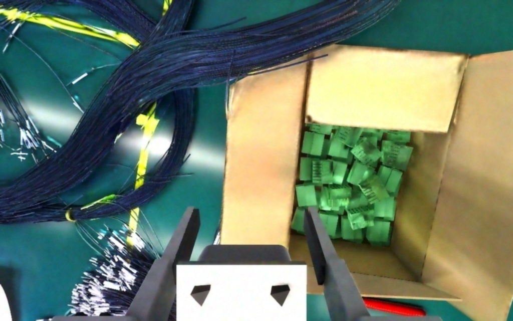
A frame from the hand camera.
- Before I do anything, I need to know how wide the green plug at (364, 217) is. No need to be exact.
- Around 3 cm, I'd say.
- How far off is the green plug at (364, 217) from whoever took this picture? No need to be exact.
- 28 cm, roughly.
